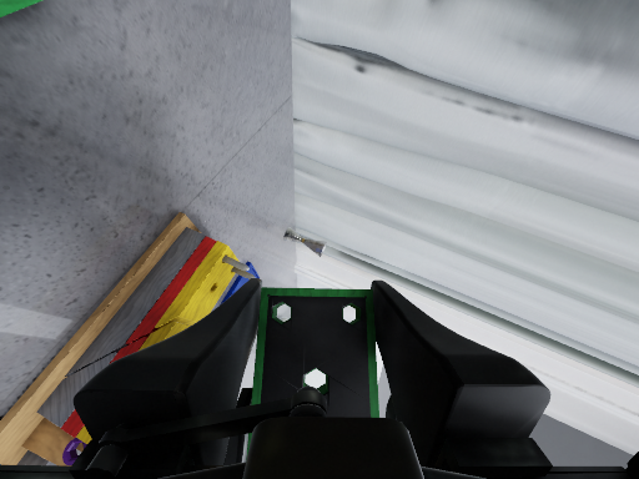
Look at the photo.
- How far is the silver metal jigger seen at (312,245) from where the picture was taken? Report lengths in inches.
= 24.9
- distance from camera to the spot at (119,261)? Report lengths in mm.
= 206
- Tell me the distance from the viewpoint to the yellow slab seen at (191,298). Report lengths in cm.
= 22.2
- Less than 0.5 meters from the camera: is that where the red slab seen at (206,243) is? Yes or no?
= yes
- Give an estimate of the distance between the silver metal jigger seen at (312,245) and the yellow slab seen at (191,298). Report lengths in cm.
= 42.6
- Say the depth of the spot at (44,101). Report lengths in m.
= 0.127
